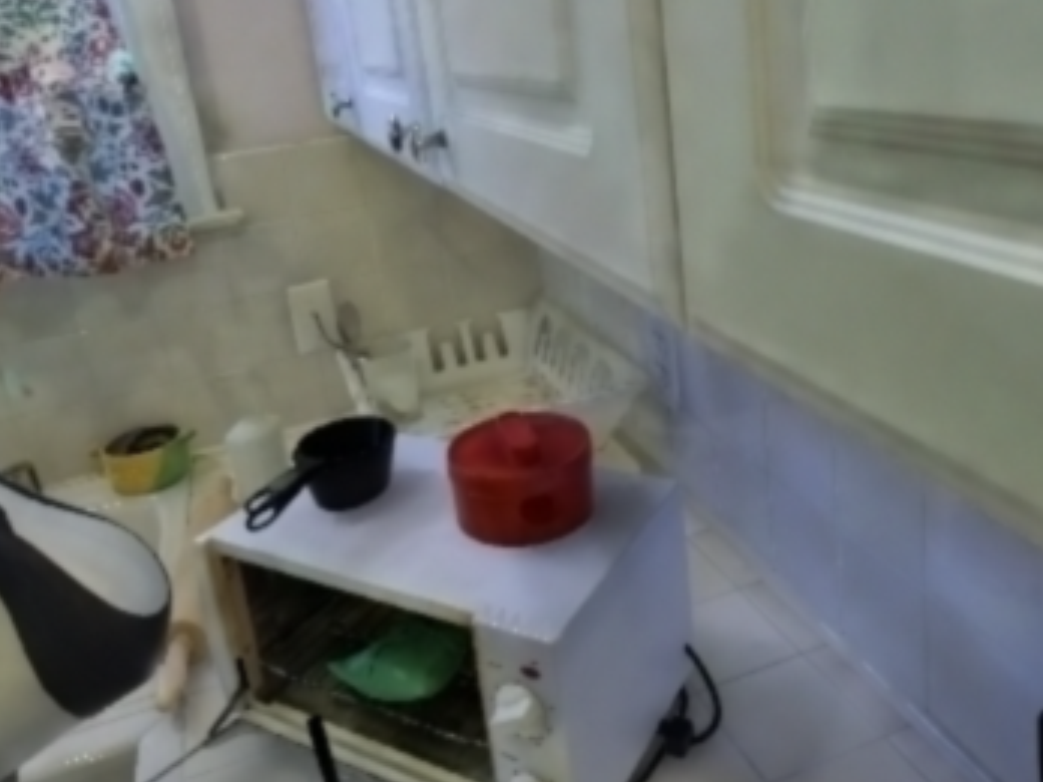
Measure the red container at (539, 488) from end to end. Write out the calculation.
Actual span ≈ 11.4 cm
Endpoints: (451, 479), (595, 479)
Span in the image = 595 - 451 = 144 px
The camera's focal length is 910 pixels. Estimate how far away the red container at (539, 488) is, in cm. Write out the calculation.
Distance from the camera = focal length * actual span / span in the image = 910 * 11.4 / 144 = 72.0 cm
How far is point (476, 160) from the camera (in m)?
0.56
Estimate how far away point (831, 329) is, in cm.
23.5
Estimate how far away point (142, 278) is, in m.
1.35
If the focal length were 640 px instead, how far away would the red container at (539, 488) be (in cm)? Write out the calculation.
Distance from the camera = focal length * actual span / span in the image = 640 * 11.4 / 144 = 50.7 cm
